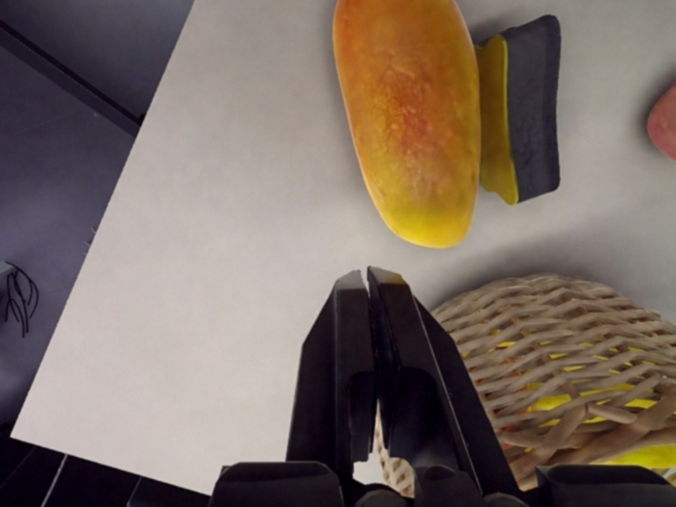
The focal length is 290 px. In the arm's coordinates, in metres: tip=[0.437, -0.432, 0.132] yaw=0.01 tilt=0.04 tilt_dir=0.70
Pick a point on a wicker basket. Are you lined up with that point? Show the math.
Wicker basket: pixel (462, 309)
Where the gripper would land: (347, 208)
Gap right in the image ≈ 0.070 m
Gap up in the image ≈ -0.058 m
Image right, in the arm's axes = (cos(yaw), sin(yaw)) = (cos(0.01), sin(0.01)) = (1.000, 0.010)
Image up, in the arm's axes = (-sin(yaw), cos(yaw)) = (-0.010, 1.000)
Move = gap right × image right + gap up × image up = 0.070 × (1.000, 0.010) + (-0.058) × (-0.010, 1.000) = (0.071, -0.057) m
Goal = tip + move = (0.437, -0.432) + (0.071, -0.057) = (0.508, -0.489) m
Length of the move = √(0.071² + (-0.057)²) = 0.091 m
Lined up (within 0.02 m)? 0.091 ≥ 0.02, so no
